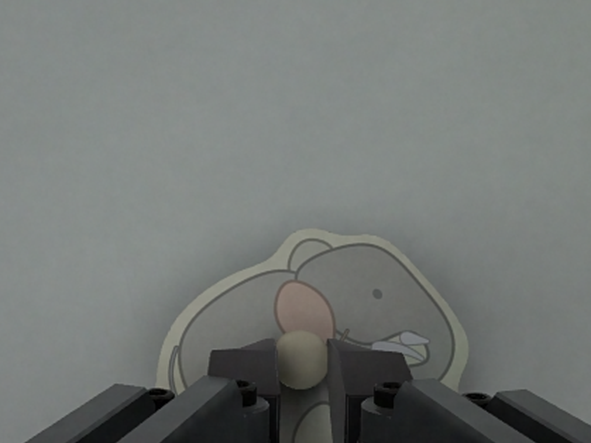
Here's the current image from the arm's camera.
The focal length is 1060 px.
Answer this for the image: the spot at <303, 422> closer to the camera than the spot at <143, 414>? Reply YES or NO. NO
Is the spot at <189, 439> nearer the camera than the spot at <363, 241>, or is it the reverse? Tell me briefly. The closer one is the spot at <189, 439>.
How far away from the viewer does the spot at <443, 339> sit? Tell me briefly. Around 0.239 m.
How far off is the spot at <446, 432> from the spot at <443, 339>? Tell me briefly. Roughly 0.095 m.
Check whether the distance from the camera to the spot at <175, 422> exceeds 0.29 m. Reply YES or NO. NO
Range to the spot at <446, 432>? Tell me briefly. I'd estimate 0.145 m.
